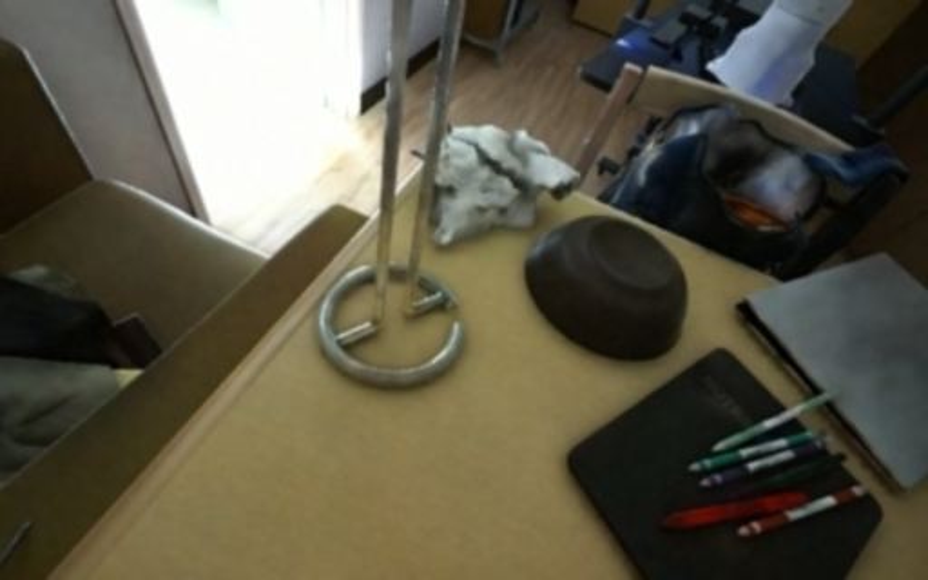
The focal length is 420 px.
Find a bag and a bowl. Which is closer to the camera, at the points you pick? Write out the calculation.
Bag: pixel (763, 191), depth ≈ 65.7 cm
Bowl: pixel (633, 314), depth ≈ 41.4 cm
Compare the depths: 41.4 < 65.7
Closer to the camera: bowl
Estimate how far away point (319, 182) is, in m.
1.617
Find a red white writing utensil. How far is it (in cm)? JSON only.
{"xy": [856, 490], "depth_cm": 38.3}
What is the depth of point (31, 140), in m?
0.727
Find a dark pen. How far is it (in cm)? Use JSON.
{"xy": [798, 472], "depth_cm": 37.9}
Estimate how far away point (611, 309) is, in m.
0.414
